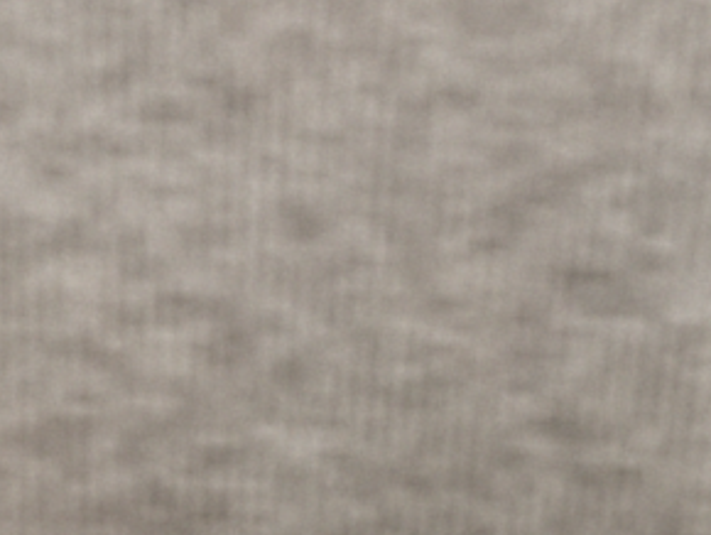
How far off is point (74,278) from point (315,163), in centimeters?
1.7 centimeters.

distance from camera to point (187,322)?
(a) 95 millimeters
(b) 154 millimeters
a

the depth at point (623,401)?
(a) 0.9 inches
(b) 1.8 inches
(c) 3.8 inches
c

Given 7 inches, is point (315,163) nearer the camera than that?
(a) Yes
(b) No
a

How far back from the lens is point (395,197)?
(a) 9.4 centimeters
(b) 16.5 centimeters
a

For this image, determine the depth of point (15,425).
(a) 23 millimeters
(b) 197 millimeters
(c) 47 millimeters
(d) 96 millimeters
d

